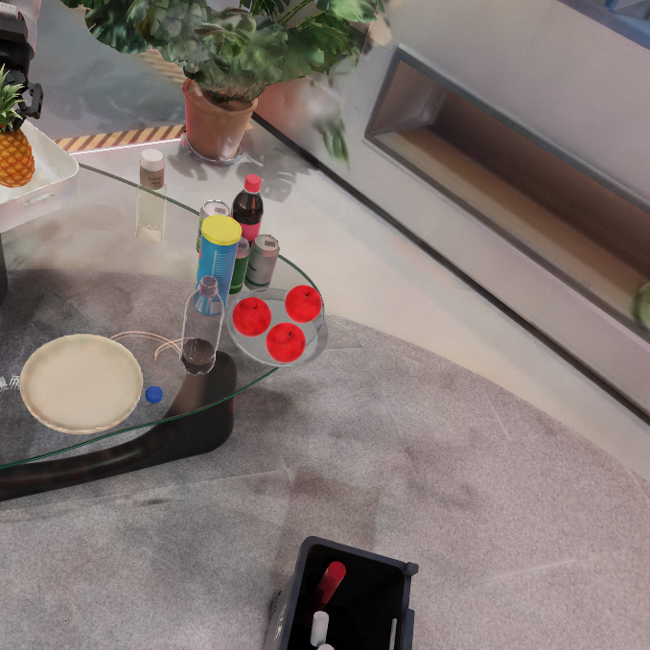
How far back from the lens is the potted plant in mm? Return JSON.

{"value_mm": 1603}

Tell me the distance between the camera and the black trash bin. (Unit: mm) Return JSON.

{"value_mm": 1110}

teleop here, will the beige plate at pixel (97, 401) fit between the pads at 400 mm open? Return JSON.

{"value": true}

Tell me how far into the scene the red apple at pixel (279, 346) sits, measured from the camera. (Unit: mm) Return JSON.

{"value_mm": 996}

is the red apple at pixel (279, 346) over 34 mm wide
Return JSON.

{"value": true}

